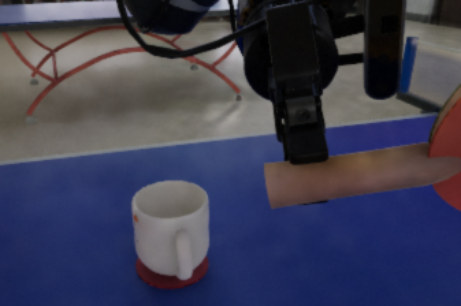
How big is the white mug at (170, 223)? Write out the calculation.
True size: about 11.6 cm
Endpoints: (170, 180), (170, 275)
Size in the image = 275 - 180 = 95 px
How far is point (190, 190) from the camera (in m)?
0.537
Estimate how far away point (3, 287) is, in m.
0.507
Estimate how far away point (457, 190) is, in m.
0.244
